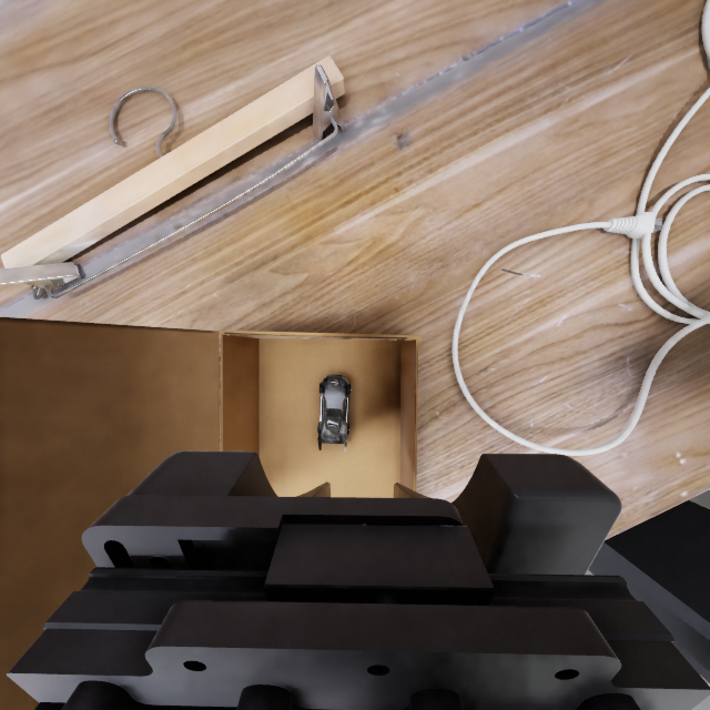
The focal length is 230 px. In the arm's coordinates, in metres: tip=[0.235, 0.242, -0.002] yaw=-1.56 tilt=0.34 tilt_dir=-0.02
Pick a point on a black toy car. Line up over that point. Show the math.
Black toy car: at (335, 432)
Spot straight below the gripper: (360, 441)
Error right in the picture ≈ -0.023 m
Error up in the picture ≈ 0.015 m
Picture right, in the arm's axes = (cos(yaw), sin(yaw)) = (cos(-1.56), sin(-1.56)) = (0.011, -1.000)
Picture up, in the arm's axes = (-sin(yaw), cos(yaw)) = (1.000, 0.011)
Move = error right × picture right + error up × picture up = -0.023 × (0.011, -1.000) + 0.015 × (1.000, 0.011) = (0.015, 0.023) m
New position = tip + move = (0.235, 0.242) + (0.015, 0.023) = (0.250, 0.265) m
Length of the move = √(0.015² + 0.023²) = 0.027 m
Lined up to begin with (within 0.02 m)? 0.027 ≥ 0.02, so no
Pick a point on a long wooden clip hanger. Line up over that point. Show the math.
Long wooden clip hanger: at (272, 108)
Spot straight below the gripper: (360, 441)
Error right in the picture ≈ -0.078 m
Error up in the picture ≈ 0.302 m
Picture right, in the arm's axes = (cos(yaw), sin(yaw)) = (cos(-1.56), sin(-1.56)) = (0.011, -1.000)
Picture up, in the arm's axes = (-sin(yaw), cos(yaw)) = (1.000, 0.011)
Move = error right × picture right + error up × picture up = -0.078 × (0.011, -1.000) + 0.302 × (1.000, 0.011) = (0.301, 0.081) m
New position = tip + move = (0.235, 0.242) + (0.301, 0.081) = (0.536, 0.323) m
Length of the move = √(0.301² + 0.081²) = 0.312 m
Lined up to begin with (within 0.02 m)? 0.312 ≥ 0.02, so no
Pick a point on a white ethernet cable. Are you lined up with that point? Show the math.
White ethernet cable: at (640, 220)
Spot straight below the gripper: (360, 441)
Error right in the picture ≈ 0.252 m
Error up in the picture ≈ 0.206 m
Picture right, in the arm's axes = (cos(yaw), sin(yaw)) = (cos(-1.56), sin(-1.56)) = (0.011, -1.000)
Picture up, in the arm's axes = (-sin(yaw), cos(yaw)) = (1.000, 0.011)
Move = error right × picture right + error up × picture up = 0.252 × (0.011, -1.000) + 0.206 × (1.000, 0.011) = (0.209, -0.250) m
New position = tip + move = (0.235, 0.242) + (0.209, -0.250) = (0.444, -0.008) m
Length of the move = √(0.209² + (-0.250)²) = 0.326 m
Lined up (within 0.02 m)? 0.326 ≥ 0.02, so no
